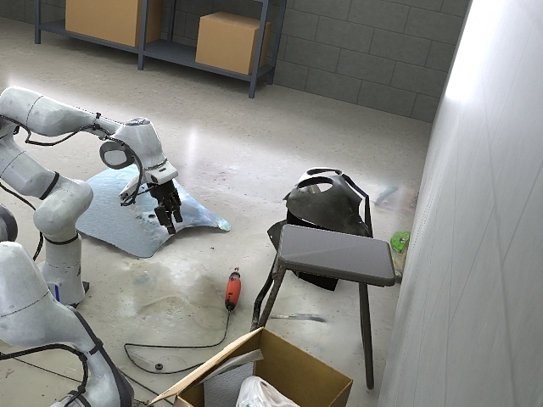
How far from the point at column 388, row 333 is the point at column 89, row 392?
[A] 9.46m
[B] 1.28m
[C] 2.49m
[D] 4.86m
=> [B] 1.28m
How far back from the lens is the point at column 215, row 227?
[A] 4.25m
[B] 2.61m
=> [B] 2.61m
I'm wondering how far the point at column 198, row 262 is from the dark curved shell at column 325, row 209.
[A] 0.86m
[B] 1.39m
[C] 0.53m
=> [C] 0.53m
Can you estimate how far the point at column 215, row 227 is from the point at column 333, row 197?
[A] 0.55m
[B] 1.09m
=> [A] 0.55m
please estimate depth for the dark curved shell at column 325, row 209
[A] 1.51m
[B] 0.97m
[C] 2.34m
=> [C] 2.34m
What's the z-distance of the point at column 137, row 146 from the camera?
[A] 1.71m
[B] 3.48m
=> [A] 1.71m
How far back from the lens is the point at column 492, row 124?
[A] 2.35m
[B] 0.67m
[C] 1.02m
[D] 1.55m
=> [C] 1.02m
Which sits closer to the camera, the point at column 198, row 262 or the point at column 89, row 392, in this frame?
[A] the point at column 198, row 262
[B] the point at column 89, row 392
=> [B] the point at column 89, row 392
